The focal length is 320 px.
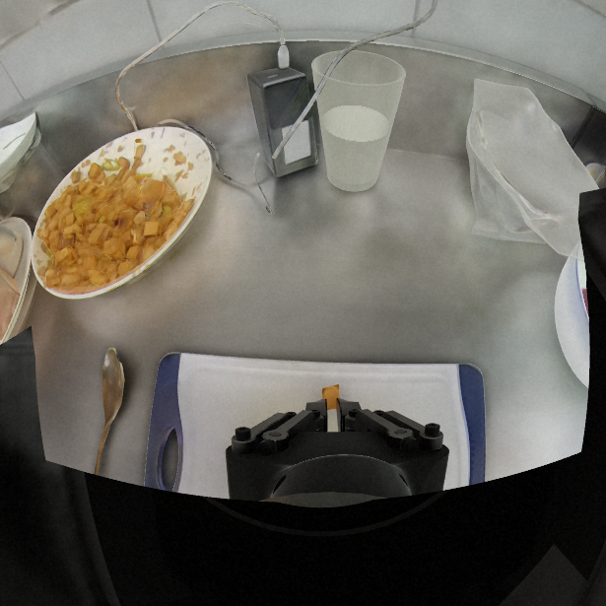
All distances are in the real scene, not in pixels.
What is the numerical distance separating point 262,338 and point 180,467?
5.40 inches

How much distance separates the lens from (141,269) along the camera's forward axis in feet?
0.871

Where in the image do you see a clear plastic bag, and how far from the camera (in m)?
(547, 165), 0.250 m

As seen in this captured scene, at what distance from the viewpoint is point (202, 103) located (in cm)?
33.0

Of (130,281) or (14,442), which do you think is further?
(130,281)

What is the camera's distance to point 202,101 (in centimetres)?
32.7

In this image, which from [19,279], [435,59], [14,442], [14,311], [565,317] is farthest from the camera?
[19,279]

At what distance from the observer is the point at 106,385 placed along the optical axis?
268 mm

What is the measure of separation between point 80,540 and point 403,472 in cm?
10.5

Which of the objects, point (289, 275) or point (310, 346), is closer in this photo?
point (310, 346)

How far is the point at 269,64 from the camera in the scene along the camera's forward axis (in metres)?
0.278

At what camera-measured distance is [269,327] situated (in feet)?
0.942

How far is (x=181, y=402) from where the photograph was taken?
9.94 inches

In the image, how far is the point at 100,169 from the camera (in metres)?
0.359

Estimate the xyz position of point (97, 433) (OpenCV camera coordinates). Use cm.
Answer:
(-20.5, 13.0, 25.1)

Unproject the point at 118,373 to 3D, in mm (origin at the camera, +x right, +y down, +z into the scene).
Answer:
(-176, 68, 263)

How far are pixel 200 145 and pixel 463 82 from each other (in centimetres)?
31.4

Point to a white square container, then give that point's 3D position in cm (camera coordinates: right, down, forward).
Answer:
(0,170), at (-40.0, -17.4, 25.6)

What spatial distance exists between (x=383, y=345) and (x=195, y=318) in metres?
0.178
